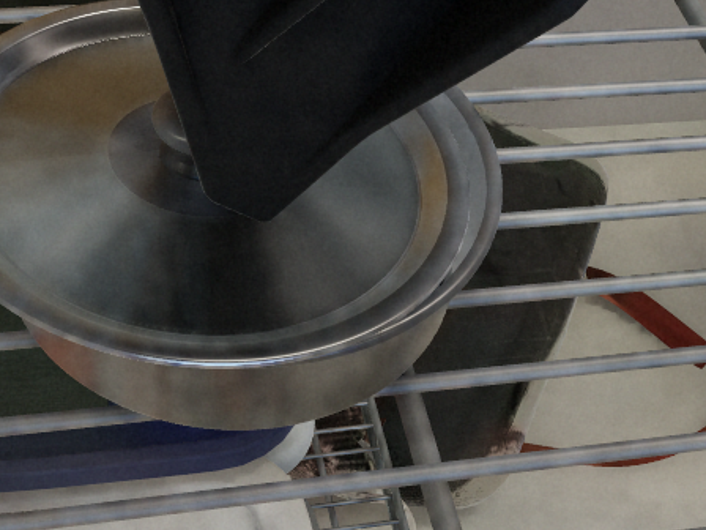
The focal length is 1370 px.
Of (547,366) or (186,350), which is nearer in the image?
(186,350)

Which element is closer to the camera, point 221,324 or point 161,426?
point 221,324

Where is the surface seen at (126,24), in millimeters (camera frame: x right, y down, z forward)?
(-45, -48, 274)

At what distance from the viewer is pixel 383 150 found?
0.260m

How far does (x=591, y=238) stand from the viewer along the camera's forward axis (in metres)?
1.222

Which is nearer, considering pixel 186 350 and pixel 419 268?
pixel 186 350

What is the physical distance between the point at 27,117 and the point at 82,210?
27mm

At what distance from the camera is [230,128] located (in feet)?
0.679

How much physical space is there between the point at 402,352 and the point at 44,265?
0.212ft

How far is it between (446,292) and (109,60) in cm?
8.3

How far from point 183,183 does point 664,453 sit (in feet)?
0.333

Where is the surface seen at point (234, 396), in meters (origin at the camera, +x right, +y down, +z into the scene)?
(-0.020, 0.022, 0.232)

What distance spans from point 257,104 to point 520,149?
115 millimetres

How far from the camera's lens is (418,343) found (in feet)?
0.814

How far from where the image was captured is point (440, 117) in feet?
0.872

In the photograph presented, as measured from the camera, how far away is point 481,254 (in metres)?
0.241

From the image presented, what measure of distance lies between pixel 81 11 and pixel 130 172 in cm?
4.9

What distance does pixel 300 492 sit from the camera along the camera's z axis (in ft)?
0.785

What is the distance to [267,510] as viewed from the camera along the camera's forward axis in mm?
720

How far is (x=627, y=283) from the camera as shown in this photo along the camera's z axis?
0.926ft

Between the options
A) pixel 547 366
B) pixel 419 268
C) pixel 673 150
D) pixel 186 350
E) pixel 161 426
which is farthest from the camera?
pixel 161 426

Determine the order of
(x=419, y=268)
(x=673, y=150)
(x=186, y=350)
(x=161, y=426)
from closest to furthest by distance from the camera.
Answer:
(x=186, y=350) → (x=419, y=268) → (x=673, y=150) → (x=161, y=426)

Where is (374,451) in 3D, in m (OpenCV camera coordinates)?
(0.015, 0.135, 0.989)
